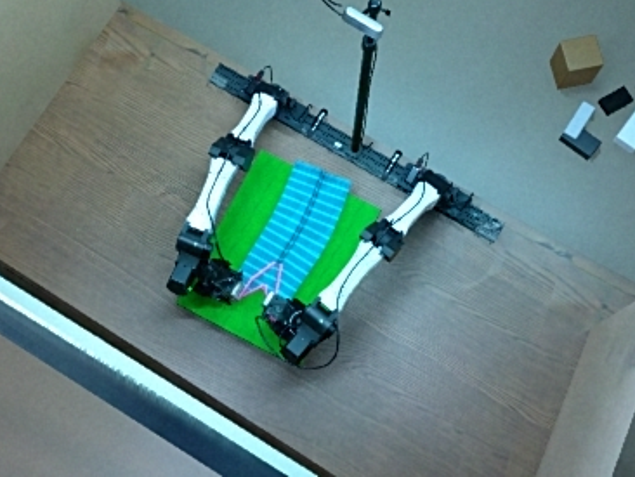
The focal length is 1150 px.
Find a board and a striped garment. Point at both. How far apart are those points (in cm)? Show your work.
Board: at (252, 219), depth ≈ 302.5 cm
Striped garment: at (327, 195), depth ≈ 302.7 cm
Difference across the image ≈ 20.7 cm
Depth difference = 302.7 - 302.5 = 0.2 cm
Total distance = √(difference across the image² + depth difference²) = √(20.7² + 0.2²) = 20.7 cm
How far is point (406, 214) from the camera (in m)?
2.828
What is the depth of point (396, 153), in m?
3.101
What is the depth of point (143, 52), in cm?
324.7
